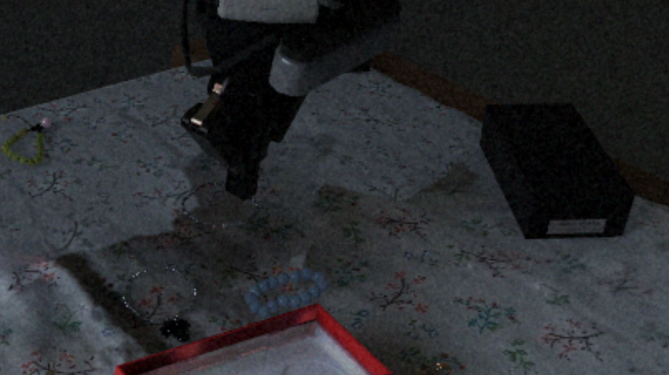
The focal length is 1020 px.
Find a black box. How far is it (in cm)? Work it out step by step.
Position in the image: (546, 153)
Endpoints: (493, 173), (617, 168)
Size in pixels = √((617 − 493)² + (173 − 168)²) = 124 px
Real size ≈ 12.8 cm
Distance from the camera = focal length × real size / size in pixels = 1020 × 12.8 / 124 = 105.3 cm
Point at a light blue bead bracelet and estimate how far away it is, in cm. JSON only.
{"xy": [292, 299], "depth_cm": 87.4}
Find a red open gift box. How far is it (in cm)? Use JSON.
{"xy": [314, 374], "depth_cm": 76.9}
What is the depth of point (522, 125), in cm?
106.9
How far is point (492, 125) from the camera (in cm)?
108.6
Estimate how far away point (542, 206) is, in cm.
96.7
